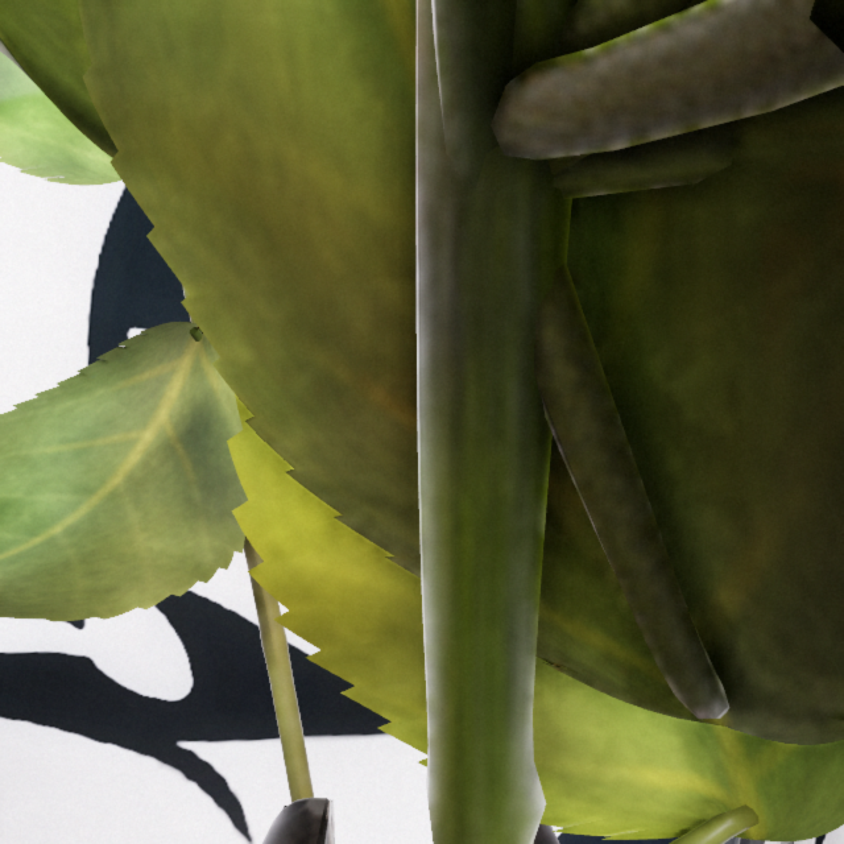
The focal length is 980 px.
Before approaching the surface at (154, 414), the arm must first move 1.7 inches left and 0.4 inches up.
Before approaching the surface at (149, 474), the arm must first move 1.6 inches left and 0.2 inches up.
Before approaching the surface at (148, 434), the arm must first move 1.7 inches left and 0.3 inches up.
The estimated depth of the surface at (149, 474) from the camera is 5.8 inches.
